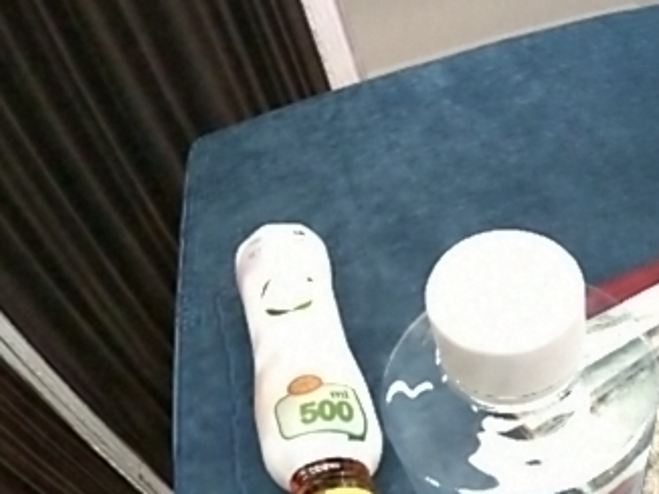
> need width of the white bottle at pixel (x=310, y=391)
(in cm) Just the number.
5.5
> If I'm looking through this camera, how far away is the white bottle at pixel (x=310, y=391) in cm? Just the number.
33.2
